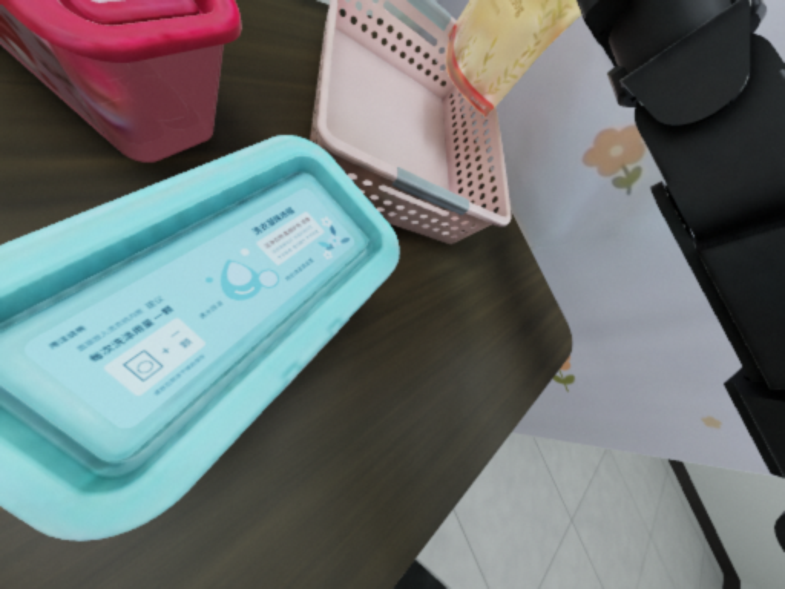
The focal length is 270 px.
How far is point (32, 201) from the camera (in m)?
0.168
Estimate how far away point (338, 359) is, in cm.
23.9
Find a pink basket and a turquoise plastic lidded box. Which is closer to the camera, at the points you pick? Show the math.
Pink basket: pixel (354, 97), depth ≈ 33.7 cm
Turquoise plastic lidded box: pixel (135, 278), depth ≈ 10.8 cm
Comparison: 10.8 < 33.7
Answer: turquoise plastic lidded box
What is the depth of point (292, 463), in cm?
20.1
